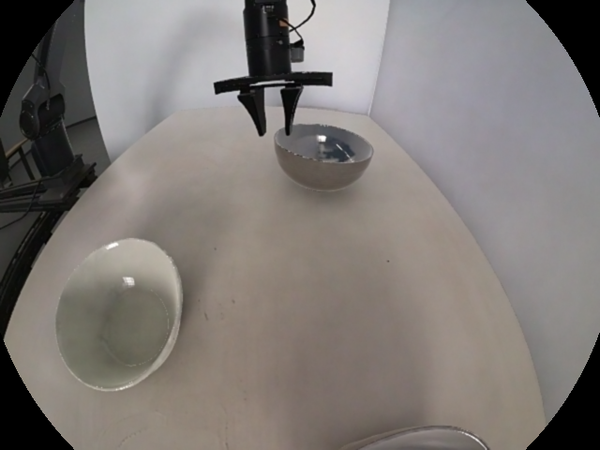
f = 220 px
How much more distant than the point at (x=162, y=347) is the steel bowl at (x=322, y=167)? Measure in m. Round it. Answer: About 0.11 metres further away.
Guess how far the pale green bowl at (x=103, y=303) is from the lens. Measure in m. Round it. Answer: Approximately 0.14 metres.
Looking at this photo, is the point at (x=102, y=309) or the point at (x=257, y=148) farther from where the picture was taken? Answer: The point at (x=257, y=148) is further away.
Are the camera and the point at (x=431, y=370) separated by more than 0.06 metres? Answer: yes
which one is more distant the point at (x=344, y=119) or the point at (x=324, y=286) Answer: The point at (x=344, y=119) is the farther one.
